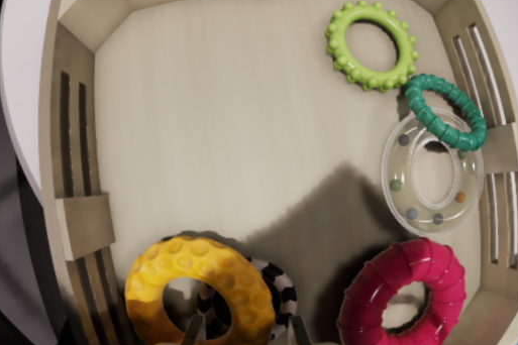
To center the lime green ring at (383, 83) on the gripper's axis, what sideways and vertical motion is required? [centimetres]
The gripper should go 8.5 centimetres right and 14.1 centimetres up.
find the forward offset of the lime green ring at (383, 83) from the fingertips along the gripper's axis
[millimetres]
14 millimetres forward.
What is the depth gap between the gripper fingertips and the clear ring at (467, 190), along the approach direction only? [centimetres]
Approx. 0.6 centimetres.
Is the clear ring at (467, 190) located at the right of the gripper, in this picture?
Yes
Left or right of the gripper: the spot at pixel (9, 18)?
Left.
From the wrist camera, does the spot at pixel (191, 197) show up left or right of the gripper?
I'm going with left.
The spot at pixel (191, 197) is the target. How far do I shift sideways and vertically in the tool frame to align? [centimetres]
To center the spot at pixel (191, 197) on the tool axis, the gripper moves 3.3 centimetres left and 7.3 centimetres up.
